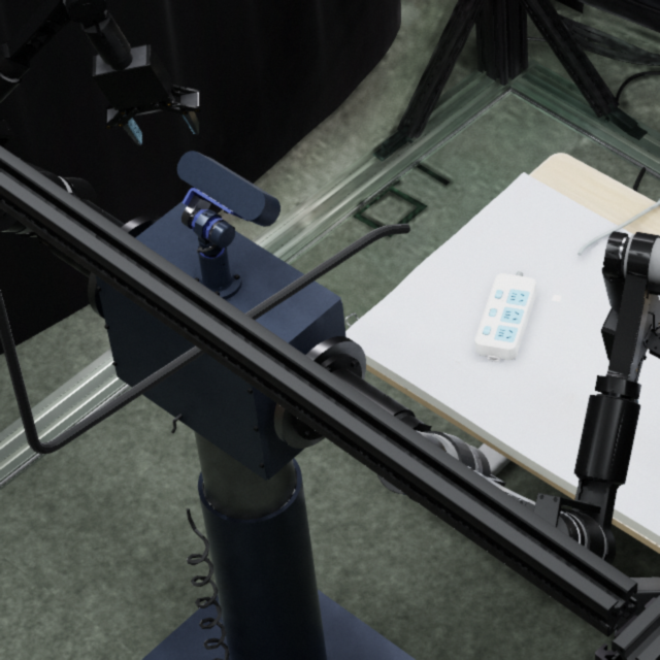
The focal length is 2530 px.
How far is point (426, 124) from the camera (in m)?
5.44
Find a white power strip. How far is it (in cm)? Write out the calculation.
Position in the image: (512, 299)
Opposite edges: (484, 309), (526, 323)
Span in pixels = sqrt((526 - 484)^2 + (323 - 309)^2) = 44 px
Real span: about 7.4 cm
Depth = focal length * real span / span in pixels = 2530 * 7.4 / 44 = 425.5 cm
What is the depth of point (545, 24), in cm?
536.3
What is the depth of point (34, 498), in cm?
488.5
